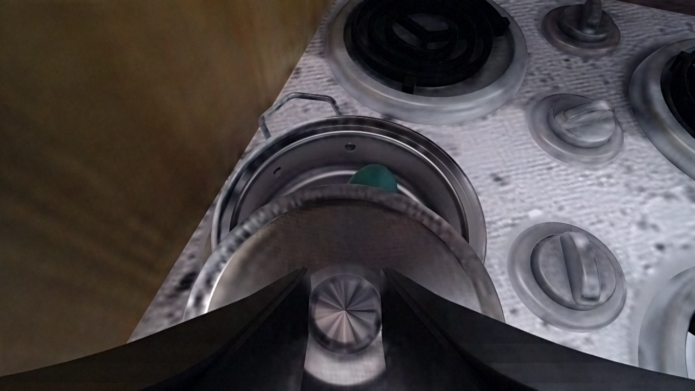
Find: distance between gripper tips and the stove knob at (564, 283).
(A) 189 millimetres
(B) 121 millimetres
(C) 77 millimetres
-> B
